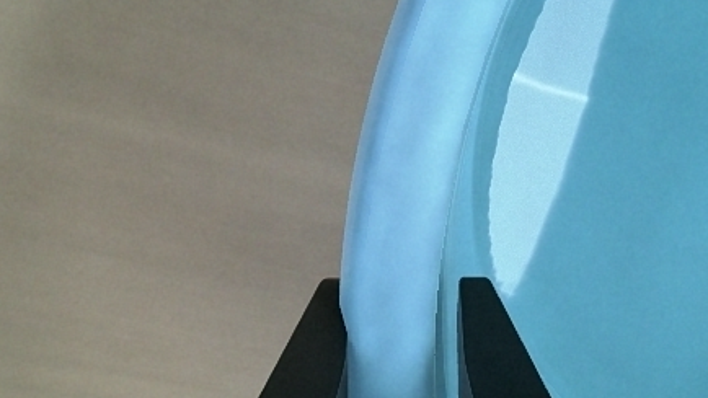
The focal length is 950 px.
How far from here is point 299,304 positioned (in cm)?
27.3

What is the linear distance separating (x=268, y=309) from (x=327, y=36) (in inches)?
3.13

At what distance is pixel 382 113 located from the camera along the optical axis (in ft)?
0.36

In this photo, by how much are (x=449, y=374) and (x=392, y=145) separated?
0.05 m

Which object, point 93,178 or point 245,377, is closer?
point 93,178

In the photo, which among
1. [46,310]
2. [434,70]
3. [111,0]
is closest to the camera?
[434,70]

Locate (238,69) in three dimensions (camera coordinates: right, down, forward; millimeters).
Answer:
(-30, -34, 249)

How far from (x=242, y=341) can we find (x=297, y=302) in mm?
19

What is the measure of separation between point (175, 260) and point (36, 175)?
0.139ft

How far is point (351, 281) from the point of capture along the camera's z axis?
117 millimetres

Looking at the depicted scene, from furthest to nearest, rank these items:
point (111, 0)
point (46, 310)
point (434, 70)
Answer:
point (46, 310)
point (111, 0)
point (434, 70)

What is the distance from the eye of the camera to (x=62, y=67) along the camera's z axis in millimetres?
244

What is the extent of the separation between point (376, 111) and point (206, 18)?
14.2 centimetres

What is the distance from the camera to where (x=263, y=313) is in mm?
273

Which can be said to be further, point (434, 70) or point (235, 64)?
point (235, 64)

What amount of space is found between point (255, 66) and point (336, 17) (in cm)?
2.5

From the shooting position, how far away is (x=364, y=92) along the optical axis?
0.837ft

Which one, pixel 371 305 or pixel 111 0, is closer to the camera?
pixel 371 305

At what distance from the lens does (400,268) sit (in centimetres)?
11.5

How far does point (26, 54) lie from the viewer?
24.2 centimetres

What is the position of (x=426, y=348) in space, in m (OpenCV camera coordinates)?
(0.009, 0.019, 0.119)

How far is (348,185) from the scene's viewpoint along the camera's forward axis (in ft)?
0.86

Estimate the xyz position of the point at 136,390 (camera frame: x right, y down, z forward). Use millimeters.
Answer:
(-61, 54, 276)
